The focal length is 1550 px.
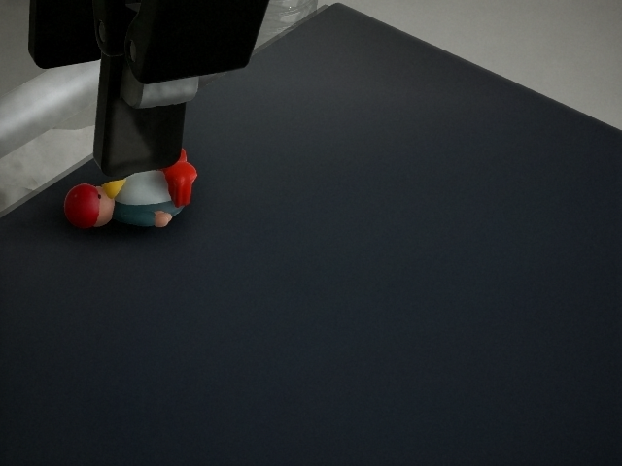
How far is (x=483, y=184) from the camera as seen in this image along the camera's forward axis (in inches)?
18.62

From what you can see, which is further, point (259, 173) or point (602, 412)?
point (259, 173)

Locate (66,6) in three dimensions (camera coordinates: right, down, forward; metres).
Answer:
(-0.067, -0.062, 0.423)

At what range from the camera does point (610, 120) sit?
881mm

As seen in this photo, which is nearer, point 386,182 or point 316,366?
point 316,366

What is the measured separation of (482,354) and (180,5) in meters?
0.137

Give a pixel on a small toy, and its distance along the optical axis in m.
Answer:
[155, 203], 0.436 m

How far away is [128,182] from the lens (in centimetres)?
43.5

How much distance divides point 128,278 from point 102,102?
0.059 metres

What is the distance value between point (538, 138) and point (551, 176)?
2.0cm

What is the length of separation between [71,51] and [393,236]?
0.347ft

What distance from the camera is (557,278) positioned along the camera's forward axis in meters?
0.442

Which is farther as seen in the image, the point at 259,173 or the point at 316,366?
the point at 259,173

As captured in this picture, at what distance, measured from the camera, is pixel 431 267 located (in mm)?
440

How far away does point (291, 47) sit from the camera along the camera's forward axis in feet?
1.716

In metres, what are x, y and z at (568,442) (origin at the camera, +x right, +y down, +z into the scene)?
(0.065, 0.053, 0.391)

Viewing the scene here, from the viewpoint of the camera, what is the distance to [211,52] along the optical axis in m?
0.350

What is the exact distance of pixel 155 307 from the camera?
415 millimetres
